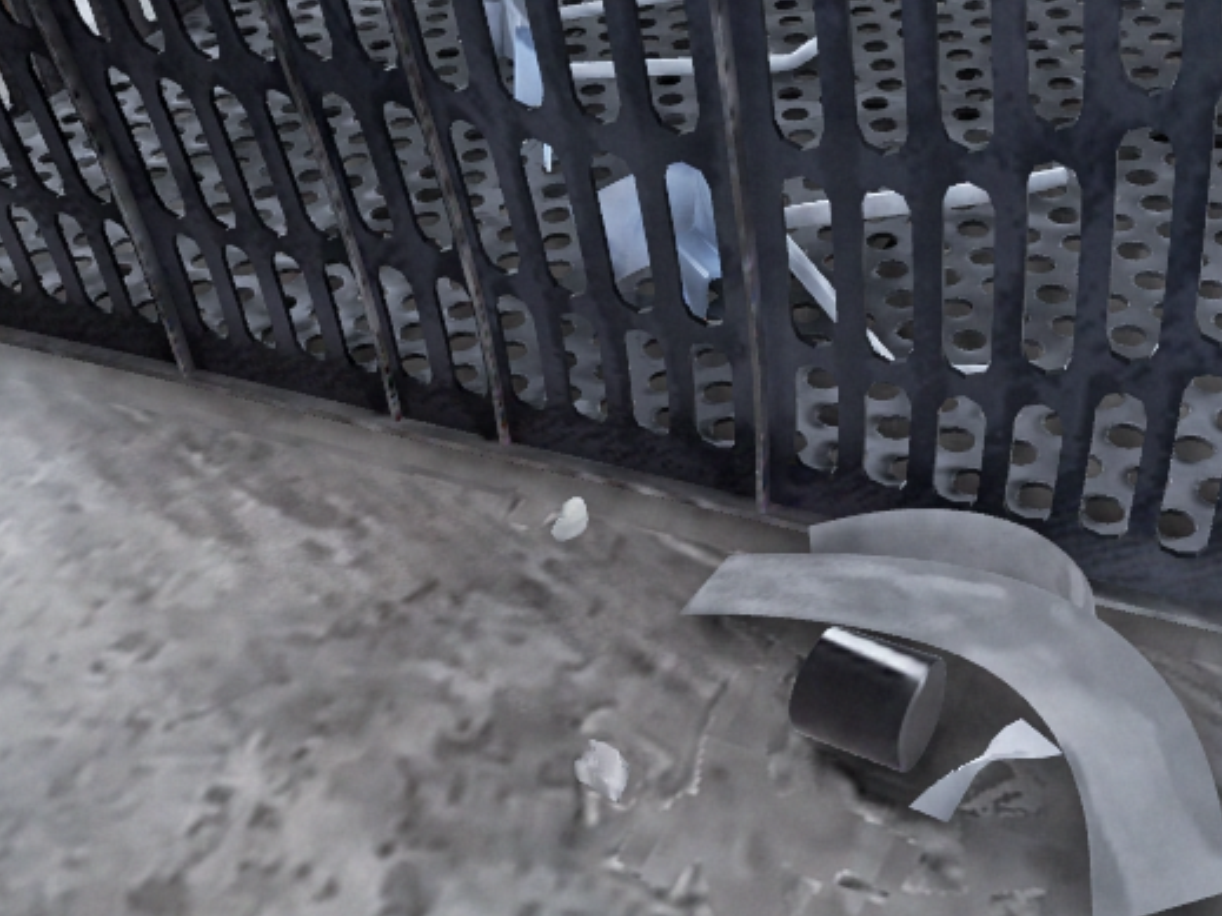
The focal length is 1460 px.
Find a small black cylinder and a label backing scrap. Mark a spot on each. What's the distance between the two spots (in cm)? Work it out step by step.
Small black cylinder: pixel (900, 709), depth ≈ 25.1 cm
Label backing scrap: pixel (1136, 872), depth ≈ 23.4 cm
Gap in the image plane ≈ 4.3 cm
Depth gap = 25.1 − 23.4 = 1.7 cm
Straight-line distance = √(gap in the image plane² + depth gap²) = √(4.3² + 1.7²) = 4.6 cm
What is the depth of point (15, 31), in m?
0.333
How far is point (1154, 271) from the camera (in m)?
0.370
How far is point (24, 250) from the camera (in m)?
0.384
